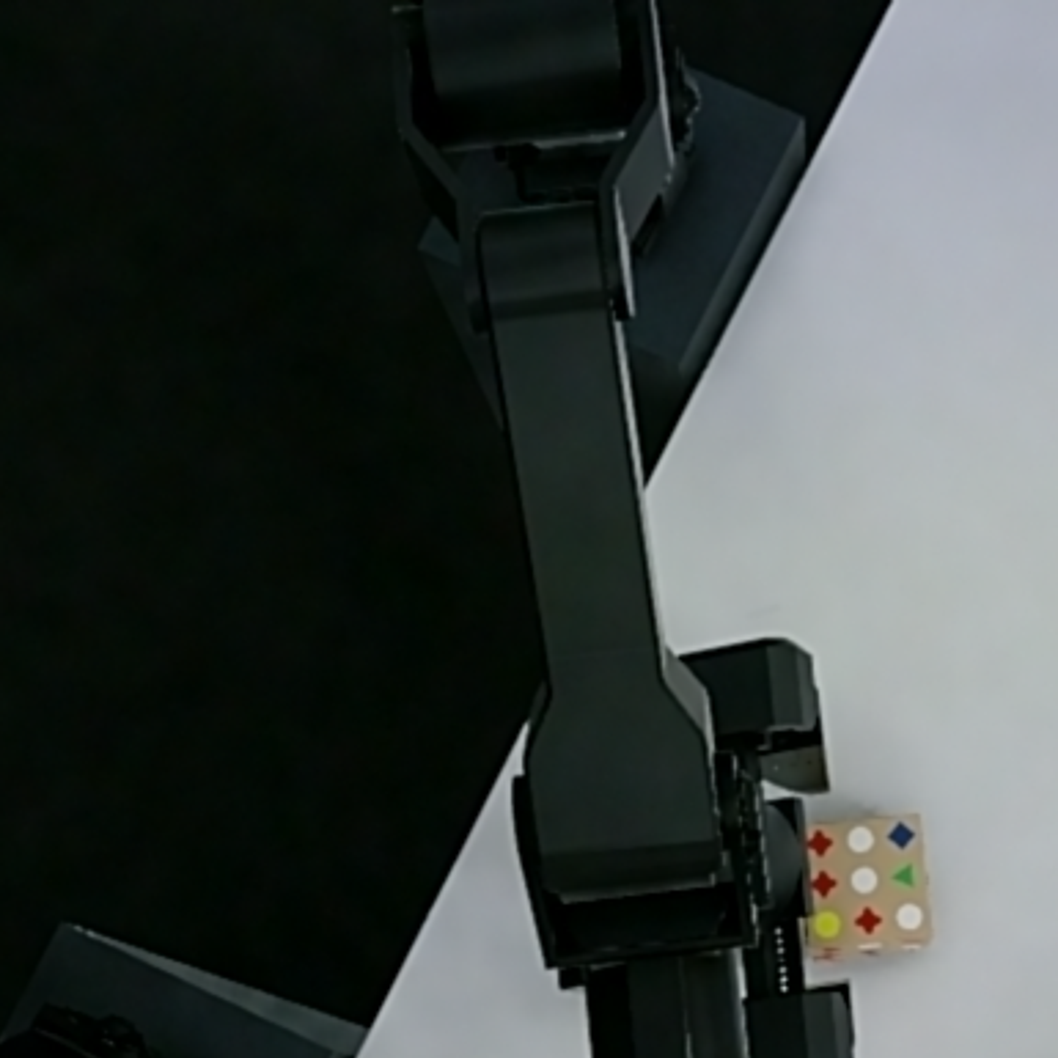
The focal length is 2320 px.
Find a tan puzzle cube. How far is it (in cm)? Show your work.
Pixel: (872, 858)
Edge pixels: (857, 819), (871, 955)
Apparent size = sqrt((871 - 857)^2 + (955 - 819)^2) = 137 px
Real size: about 6.3 cm
Distance = focal length * real size / apparent size = 2320 * 6.3 / 137 = 106.7 cm
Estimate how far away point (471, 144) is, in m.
0.748
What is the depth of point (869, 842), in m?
1.035
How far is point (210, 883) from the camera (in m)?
1.844
